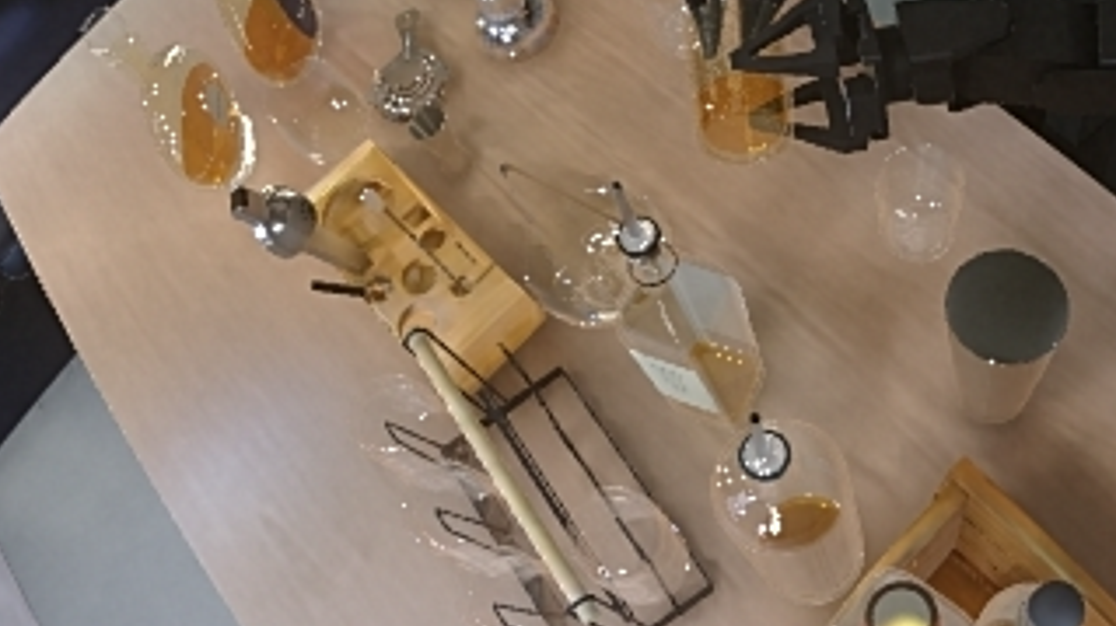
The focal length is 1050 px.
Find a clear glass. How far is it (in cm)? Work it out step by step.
Position in the image: (634, 543)
Opposite edges: (594, 580), (660, 514)
Size in pixels = sqrt((660 - 594)^2 + (580 - 514)^2) = 93 px
Physical size: about 5.9 cm
Distance = focal length * physical size / size in pixels = 1050 * 5.9 / 93 = 66.6 cm
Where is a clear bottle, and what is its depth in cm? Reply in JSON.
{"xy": [690, 299], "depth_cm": 65.4}
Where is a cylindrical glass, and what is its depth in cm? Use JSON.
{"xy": [753, 127], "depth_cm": 69.8}
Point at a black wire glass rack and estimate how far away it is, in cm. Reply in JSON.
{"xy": [439, 375], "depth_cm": 71.7}
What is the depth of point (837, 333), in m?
0.835
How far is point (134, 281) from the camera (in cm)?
107.5
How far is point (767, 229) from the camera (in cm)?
87.9
